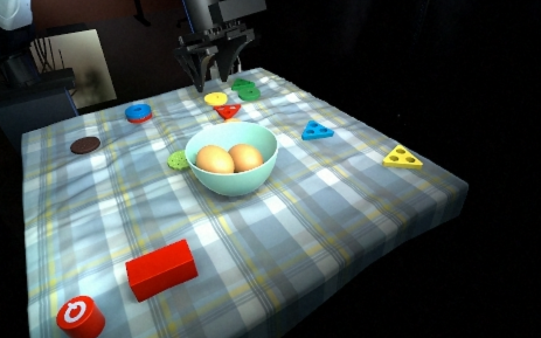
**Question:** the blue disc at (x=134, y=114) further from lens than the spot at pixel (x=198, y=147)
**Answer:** Yes

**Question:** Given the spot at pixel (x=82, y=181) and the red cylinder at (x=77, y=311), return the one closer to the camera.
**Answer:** The red cylinder at (x=77, y=311), by the look of it.

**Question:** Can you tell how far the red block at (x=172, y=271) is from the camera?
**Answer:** Approximately 11.9 in.

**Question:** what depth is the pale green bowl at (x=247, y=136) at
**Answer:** 17.9 in or so.

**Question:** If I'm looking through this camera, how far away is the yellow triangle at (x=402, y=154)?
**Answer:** That's 18.0 in.

